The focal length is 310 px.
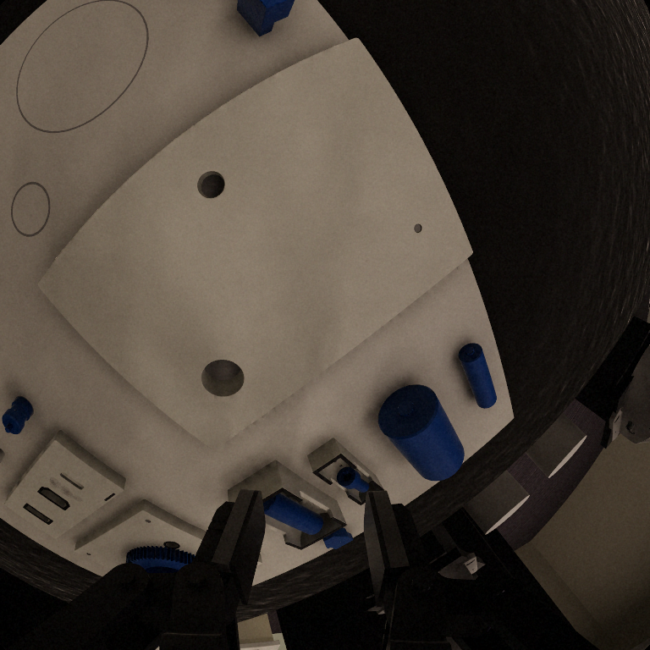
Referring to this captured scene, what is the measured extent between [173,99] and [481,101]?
0.475 feet

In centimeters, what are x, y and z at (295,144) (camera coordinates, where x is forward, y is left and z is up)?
(9.2, 1.0, 6.0)

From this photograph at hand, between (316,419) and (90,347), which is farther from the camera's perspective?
(316,419)

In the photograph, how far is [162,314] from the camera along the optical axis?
10.1 cm

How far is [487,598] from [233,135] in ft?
0.482

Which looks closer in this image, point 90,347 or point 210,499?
point 90,347

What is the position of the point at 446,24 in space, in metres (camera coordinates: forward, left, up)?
(0.098, -0.061, 0.152)

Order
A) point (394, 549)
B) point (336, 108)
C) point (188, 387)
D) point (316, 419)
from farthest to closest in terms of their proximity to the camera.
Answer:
point (316, 419)
point (188, 387)
point (336, 108)
point (394, 549)

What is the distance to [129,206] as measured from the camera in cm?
8.4

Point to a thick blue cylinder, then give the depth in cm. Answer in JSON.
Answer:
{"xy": [440, 453], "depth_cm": 14.8}

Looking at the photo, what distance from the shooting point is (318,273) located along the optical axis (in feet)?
0.369

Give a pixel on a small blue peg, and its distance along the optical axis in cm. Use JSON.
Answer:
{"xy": [18, 413], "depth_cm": 9.5}

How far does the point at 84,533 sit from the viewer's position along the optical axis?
0.146 metres

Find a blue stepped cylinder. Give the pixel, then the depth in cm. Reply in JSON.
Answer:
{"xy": [346, 473], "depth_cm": 17.1}

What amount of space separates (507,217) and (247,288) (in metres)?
0.146

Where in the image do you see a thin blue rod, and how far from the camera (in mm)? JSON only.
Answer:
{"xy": [472, 357], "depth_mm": 157}

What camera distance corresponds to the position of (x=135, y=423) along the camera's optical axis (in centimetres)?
12.8

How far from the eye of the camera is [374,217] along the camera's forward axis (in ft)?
0.360

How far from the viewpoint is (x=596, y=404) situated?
41.1 cm

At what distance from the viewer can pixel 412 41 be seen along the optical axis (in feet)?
0.328

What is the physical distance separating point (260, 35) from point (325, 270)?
3.84 inches
